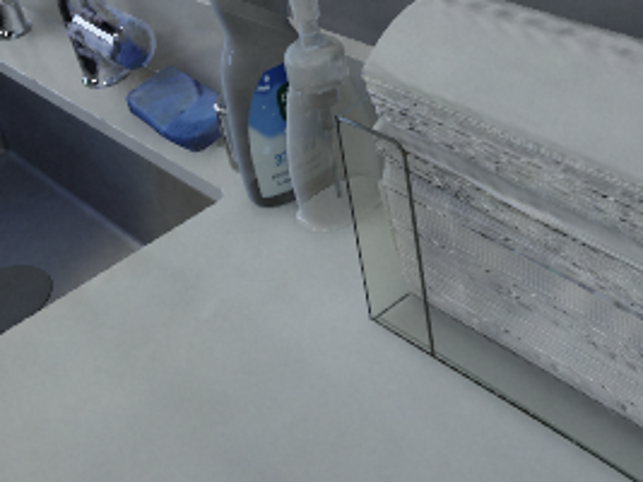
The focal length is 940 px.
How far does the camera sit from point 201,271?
2.296ft

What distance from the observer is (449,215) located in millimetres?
541

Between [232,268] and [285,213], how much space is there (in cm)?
7.2

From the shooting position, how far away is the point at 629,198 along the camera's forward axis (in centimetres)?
41.1

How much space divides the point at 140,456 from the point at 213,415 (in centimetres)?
5.1

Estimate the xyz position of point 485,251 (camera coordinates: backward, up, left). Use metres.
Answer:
(-0.536, -0.007, -0.092)

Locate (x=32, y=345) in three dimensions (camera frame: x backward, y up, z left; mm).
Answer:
(-664, -75, 207)

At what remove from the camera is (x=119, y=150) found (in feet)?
3.063

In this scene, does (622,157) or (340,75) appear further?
(340,75)

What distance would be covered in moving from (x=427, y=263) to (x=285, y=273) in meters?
0.128

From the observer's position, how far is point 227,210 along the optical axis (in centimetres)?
75.7

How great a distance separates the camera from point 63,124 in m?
1.023

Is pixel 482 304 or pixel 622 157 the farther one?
pixel 482 304

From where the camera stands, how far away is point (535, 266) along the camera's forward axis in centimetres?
50.6

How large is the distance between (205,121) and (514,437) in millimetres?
439

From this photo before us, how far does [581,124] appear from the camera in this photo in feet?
1.392
